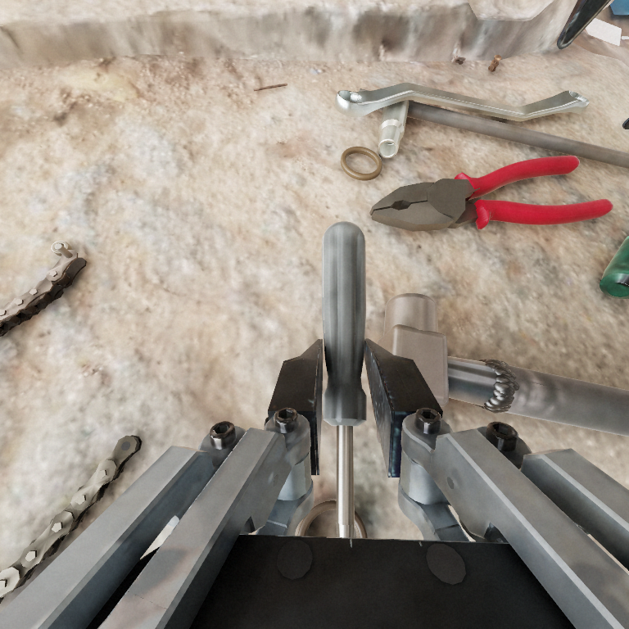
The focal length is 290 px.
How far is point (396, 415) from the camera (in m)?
0.069
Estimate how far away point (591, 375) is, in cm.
18.6
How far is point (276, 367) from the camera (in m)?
0.163
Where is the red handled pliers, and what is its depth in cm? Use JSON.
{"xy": [400, 206], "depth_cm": 21.3}
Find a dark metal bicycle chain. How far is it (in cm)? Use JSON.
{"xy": [110, 468], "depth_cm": 12.6}
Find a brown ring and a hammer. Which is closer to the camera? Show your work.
Brown ring: at (377, 163), depth: about 23.0 cm
Hammer: at (528, 395), depth: about 14.7 cm
Comparison: 14.7 < 23.0
Closer: hammer
